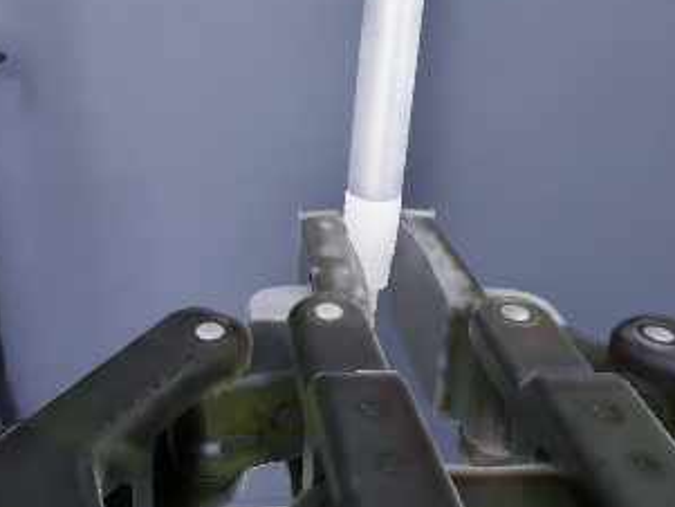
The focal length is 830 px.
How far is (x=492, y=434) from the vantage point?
136mm

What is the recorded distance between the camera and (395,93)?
150mm

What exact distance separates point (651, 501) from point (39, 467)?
0.206ft

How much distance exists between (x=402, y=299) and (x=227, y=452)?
0.054m

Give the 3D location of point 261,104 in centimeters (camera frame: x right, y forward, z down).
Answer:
(-2.0, 21.9, -4.0)

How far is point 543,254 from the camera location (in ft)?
0.789

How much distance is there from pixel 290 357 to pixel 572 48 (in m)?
0.135

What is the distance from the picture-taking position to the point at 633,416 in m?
0.104

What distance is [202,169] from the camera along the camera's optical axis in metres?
0.224

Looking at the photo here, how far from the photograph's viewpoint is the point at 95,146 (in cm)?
21.9

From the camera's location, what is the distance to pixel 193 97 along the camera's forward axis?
0.216 m

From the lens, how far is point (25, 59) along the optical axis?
208 millimetres

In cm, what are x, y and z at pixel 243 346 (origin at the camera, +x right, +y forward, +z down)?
(-1.4, 11.9, 1.3)

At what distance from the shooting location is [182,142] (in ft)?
0.723

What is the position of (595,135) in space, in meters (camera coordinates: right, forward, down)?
(0.066, 0.230, -0.032)

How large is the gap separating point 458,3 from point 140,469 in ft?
0.501
